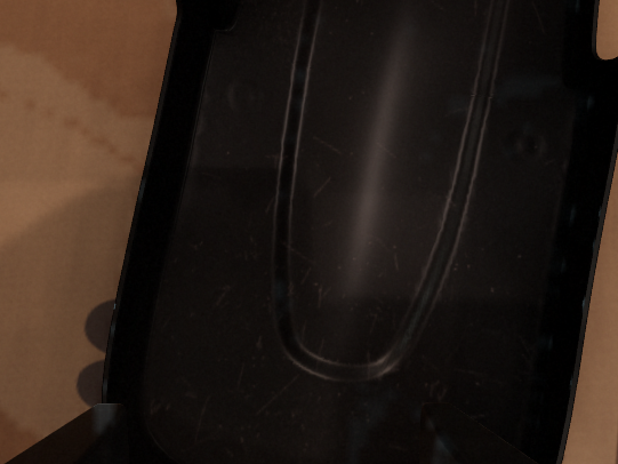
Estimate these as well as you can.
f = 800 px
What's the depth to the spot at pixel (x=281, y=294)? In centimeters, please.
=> 27 cm
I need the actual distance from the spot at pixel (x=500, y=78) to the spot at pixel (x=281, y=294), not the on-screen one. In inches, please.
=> 4 in
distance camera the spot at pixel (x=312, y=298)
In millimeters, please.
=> 271 mm
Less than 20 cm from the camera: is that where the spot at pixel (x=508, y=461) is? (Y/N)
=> Y
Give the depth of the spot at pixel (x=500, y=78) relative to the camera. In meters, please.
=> 0.29 m
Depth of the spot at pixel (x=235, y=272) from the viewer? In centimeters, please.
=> 27 cm
